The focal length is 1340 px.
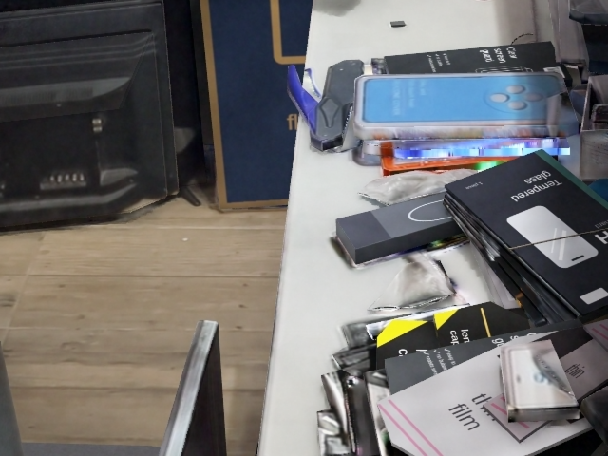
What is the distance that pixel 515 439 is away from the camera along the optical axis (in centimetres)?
85.2

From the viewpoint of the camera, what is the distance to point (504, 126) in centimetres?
119.1

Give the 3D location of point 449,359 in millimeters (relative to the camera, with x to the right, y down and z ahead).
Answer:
(101, 91, 927)

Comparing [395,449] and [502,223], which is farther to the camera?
[502,223]

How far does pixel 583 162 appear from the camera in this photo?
116.1cm

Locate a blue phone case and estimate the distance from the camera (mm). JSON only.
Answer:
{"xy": [468, 98], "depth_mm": 1231}

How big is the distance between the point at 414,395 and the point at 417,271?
0.615ft

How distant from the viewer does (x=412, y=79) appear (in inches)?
49.88

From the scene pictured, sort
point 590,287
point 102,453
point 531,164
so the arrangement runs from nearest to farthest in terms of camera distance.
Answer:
point 590,287
point 531,164
point 102,453

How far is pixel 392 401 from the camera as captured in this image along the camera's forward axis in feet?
2.913

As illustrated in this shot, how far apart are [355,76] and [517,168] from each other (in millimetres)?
271

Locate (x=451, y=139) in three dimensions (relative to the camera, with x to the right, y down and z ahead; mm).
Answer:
(133, -80, 1199)

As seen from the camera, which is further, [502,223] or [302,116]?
[302,116]

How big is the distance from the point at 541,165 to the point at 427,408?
321 millimetres

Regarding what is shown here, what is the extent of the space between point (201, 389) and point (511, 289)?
1.513ft

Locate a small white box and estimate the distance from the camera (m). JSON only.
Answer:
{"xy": [537, 392], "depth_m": 0.870}

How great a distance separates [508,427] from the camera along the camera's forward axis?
858 mm

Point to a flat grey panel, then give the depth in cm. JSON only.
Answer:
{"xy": [192, 425], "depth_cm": 132.7}

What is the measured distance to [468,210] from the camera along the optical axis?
108.0cm

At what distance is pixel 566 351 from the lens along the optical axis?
92.5 centimetres

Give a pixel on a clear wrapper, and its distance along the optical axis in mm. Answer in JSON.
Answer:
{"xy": [416, 278], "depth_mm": 1053}
